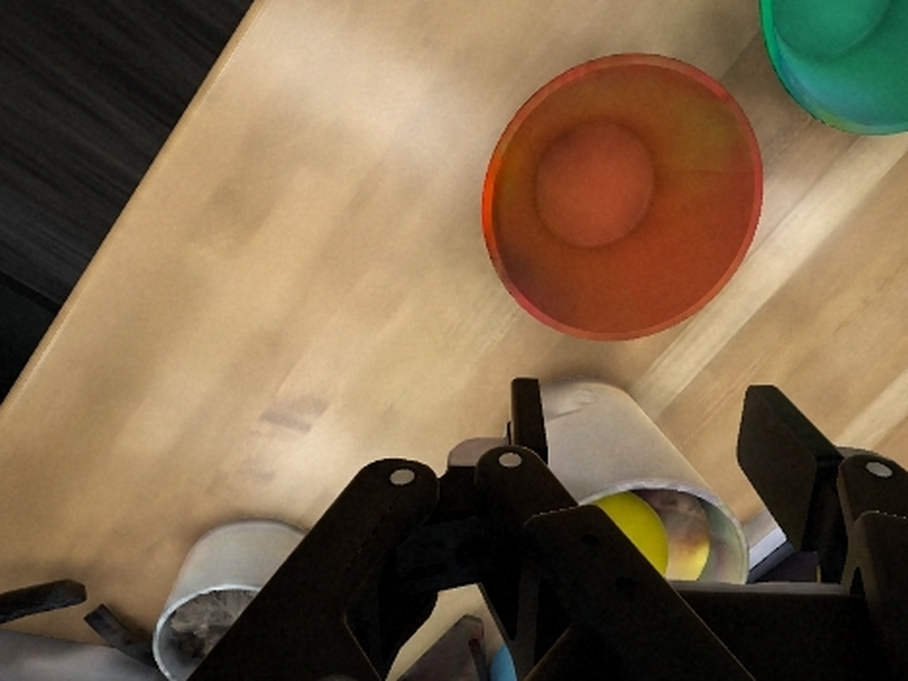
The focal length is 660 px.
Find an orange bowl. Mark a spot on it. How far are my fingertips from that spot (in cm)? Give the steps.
Where the fingertips would meet: pixel (637, 411), depth: about 16.6 cm
Orange bowl: pixel (564, 196), depth: about 32.9 cm
Ahead = object depth - fingertip depth = 32.9 - 16.6 = 16.3 cm
Right of the fingertips: about -0.4 cm
Down from the fingertips: about -8.8 cm
Total distance = sqrt(ahead^2 + right^2 + down^2) = sqrt(16.3^2 + (-0.4)^2 + (-8.8)^2) = 18.5 cm
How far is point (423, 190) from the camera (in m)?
0.321
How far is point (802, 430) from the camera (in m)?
0.136
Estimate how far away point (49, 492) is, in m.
0.358
